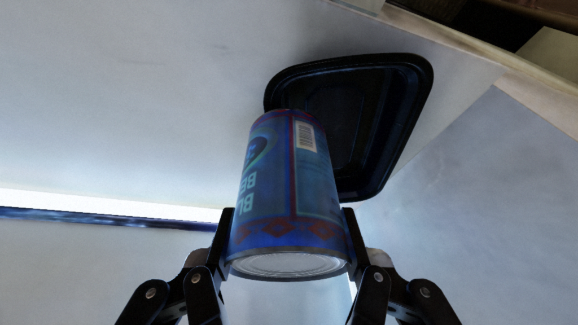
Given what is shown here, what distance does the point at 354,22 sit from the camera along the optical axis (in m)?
0.17

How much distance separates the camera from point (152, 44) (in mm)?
173

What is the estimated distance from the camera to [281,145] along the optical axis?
0.13 m

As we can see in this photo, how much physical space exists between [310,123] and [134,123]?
0.733ft

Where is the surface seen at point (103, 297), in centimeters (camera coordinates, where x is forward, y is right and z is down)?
(27.7, -26.8, 19.5)

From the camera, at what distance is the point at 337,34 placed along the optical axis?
171mm

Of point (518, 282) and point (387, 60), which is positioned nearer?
point (387, 60)

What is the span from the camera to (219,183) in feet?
1.09

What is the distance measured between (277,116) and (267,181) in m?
0.06

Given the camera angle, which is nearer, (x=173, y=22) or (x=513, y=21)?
(x=173, y=22)

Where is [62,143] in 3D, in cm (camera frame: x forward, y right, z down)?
(25.4, -30.1, -2.6)

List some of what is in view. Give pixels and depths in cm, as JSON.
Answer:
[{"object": "blue can", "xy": [298, 244], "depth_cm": 8.7}]

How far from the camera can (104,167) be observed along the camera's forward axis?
29.2cm

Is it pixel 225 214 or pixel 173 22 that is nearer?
pixel 225 214

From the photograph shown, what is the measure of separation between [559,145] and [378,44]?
0.17 m

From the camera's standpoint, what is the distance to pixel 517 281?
171mm

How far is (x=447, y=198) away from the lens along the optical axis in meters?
0.24

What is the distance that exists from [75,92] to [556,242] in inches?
18.36
